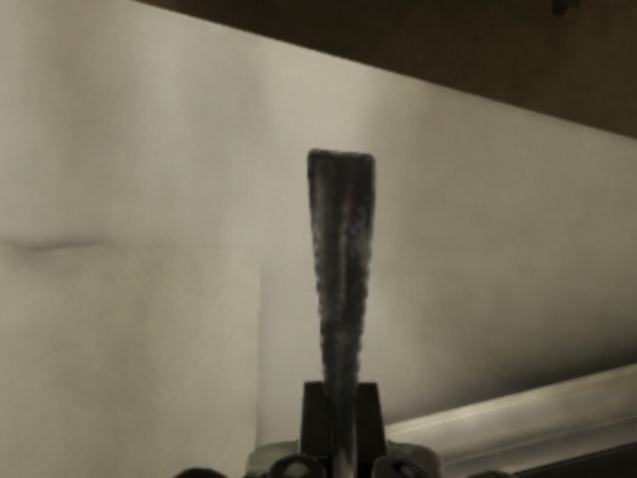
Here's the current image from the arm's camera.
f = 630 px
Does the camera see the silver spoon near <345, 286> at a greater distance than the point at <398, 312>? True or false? False.
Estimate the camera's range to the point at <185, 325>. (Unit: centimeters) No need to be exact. Somewhere near 27 cm.
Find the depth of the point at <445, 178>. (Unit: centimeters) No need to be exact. 26 cm or so.
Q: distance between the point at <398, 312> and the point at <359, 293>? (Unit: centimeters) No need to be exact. Looks like 12 cm.
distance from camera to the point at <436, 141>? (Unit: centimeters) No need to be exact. Close to 26 cm.
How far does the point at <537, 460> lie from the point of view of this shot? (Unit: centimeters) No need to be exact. It's roughly 28 cm from the lens.
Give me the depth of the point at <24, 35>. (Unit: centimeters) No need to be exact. It's about 25 cm away.
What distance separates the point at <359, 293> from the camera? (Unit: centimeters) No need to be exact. Around 16 cm.
